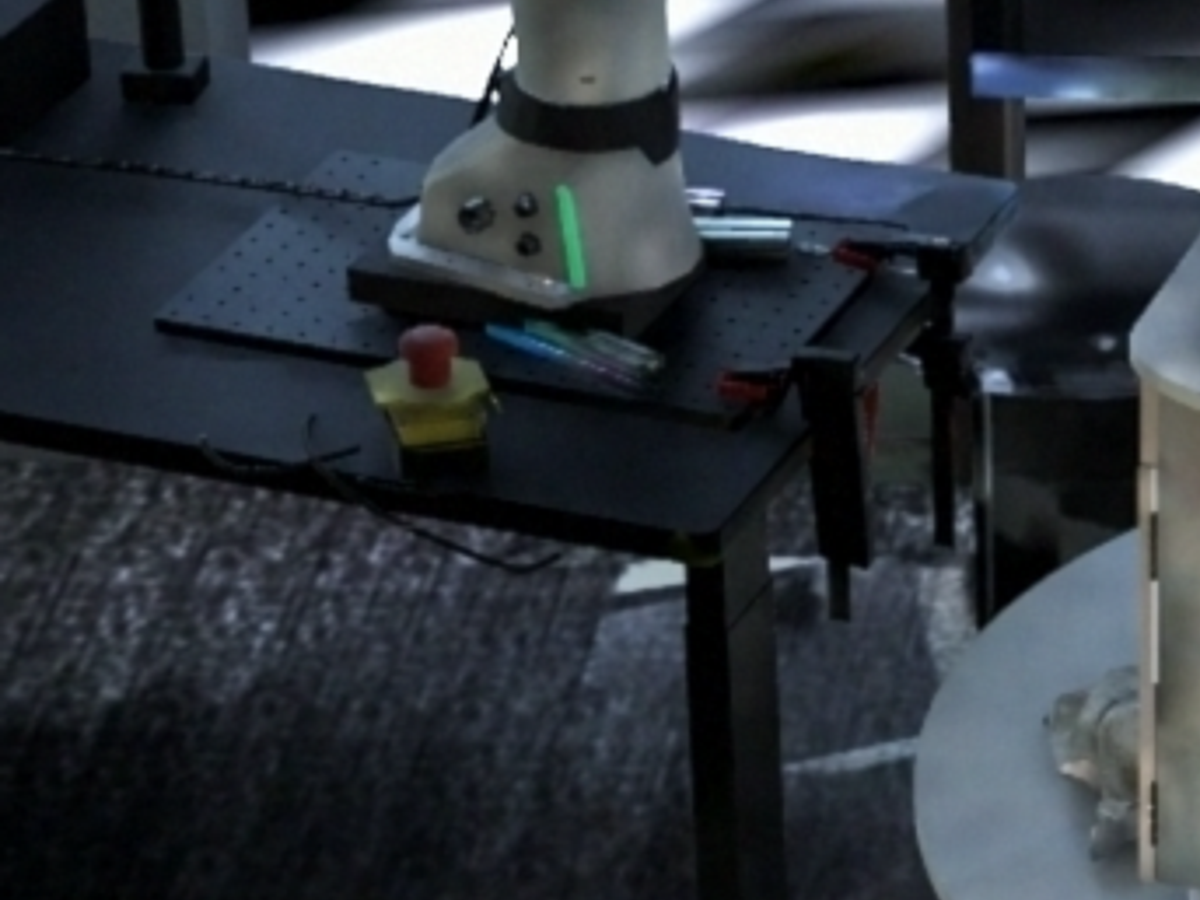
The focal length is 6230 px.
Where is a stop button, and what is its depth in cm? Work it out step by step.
Position in the image: (418, 414)
Endpoints: (411, 329), (457, 475)
Apparent size = √((457 − 411)² + (475 − 329)²) = 153 px
Physical size ≈ 10.5 cm
Depth = focal length × physical size / apparent size = 6230 × 10.5 / 153 = 427.5 cm
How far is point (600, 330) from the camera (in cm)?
439.6
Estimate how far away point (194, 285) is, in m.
4.516
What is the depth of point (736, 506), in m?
4.254
